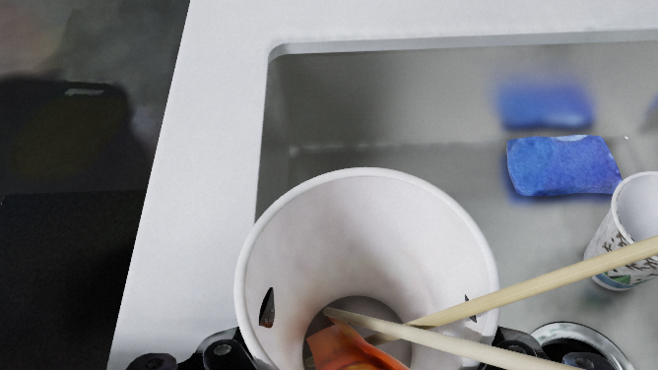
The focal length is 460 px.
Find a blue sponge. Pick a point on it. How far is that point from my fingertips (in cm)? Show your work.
Where the fingertips would meet: pixel (366, 294), depth ≈ 19.7 cm
Blue sponge: pixel (555, 155), depth ≈ 53.1 cm
Forward = object depth − fingertip depth = 53.1 − 19.7 = 33.4 cm
Right of the fingertips ≈ 22.3 cm
Down from the fingertips ≈ -8.9 cm
Distance = √(forward² + right² + down²) = √(33.4² + 22.3² + (-8.9)²) = 41.1 cm
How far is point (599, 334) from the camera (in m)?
0.454
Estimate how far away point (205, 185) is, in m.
0.345
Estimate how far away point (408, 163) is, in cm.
55.4
